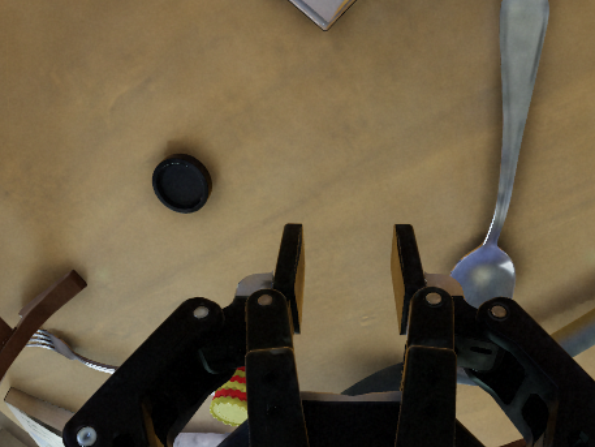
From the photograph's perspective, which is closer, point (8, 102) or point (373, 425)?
point (373, 425)

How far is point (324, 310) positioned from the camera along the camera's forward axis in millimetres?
241

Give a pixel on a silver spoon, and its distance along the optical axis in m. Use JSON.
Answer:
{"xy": [481, 286], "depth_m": 0.213}

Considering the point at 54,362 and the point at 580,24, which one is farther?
the point at 54,362

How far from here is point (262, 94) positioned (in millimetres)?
175

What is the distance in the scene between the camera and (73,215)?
228 mm

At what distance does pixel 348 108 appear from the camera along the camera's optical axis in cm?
17.4

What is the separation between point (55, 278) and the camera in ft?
0.86

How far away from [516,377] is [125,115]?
0.20 m

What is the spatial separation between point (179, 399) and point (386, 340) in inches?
6.83

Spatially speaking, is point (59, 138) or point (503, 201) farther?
point (59, 138)

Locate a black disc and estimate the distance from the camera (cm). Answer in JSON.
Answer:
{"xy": [176, 192], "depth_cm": 20.4}

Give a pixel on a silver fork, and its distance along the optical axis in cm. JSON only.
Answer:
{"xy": [63, 348], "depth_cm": 30.3}

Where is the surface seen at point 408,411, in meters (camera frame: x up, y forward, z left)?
(-0.039, 0.078, -0.022)

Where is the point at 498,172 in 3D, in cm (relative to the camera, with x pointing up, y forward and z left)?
(2.4, 18.0, -9.6)

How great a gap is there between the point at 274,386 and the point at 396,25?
0.14m

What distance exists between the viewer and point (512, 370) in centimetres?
10.6

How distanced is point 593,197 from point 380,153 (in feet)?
0.40

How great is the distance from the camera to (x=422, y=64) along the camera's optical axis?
0.520 ft

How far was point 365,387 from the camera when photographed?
0.25 metres
